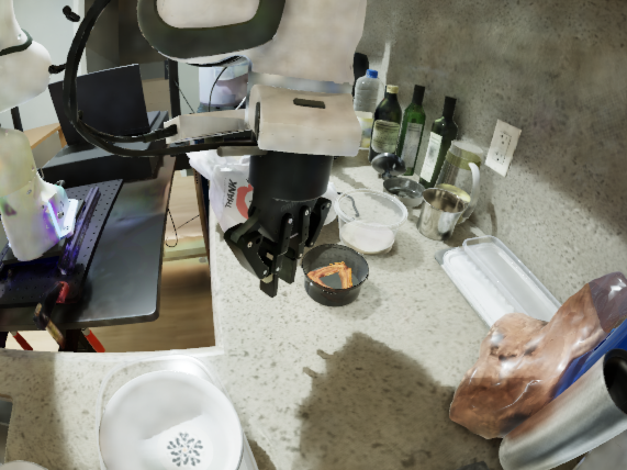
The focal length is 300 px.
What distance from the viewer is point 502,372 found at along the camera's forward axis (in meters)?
0.296

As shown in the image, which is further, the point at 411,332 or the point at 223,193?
the point at 223,193

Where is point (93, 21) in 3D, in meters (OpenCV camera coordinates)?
(-0.096, -0.089, 0.078)

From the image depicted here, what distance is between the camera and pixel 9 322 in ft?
1.049

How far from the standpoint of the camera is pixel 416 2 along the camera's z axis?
0.674 meters

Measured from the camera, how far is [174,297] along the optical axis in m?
1.483

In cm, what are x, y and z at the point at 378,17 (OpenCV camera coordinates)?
(24.5, -82.0, 88.9)

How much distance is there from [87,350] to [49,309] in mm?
243

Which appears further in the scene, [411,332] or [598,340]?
[411,332]

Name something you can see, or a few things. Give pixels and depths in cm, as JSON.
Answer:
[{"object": "steel tumbler", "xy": [557, 429], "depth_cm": 17.1}, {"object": "grey bowl", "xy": [326, 252], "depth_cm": 50.4}, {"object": "white bowl", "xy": [197, 459], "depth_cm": 24.0}, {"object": "brown bag", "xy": [495, 382], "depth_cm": 29.4}, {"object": "clear lid", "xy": [514, 281], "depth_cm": 48.6}]

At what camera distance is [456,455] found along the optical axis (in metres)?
0.257

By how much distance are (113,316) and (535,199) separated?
79.7 cm

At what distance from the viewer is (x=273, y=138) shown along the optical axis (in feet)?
0.539

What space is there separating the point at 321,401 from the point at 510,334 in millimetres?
268

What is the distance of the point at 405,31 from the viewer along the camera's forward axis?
0.767 m

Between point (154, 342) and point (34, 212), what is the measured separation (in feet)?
3.460

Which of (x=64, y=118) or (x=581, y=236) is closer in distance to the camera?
(x=581, y=236)

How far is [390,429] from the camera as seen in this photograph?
0.292 metres
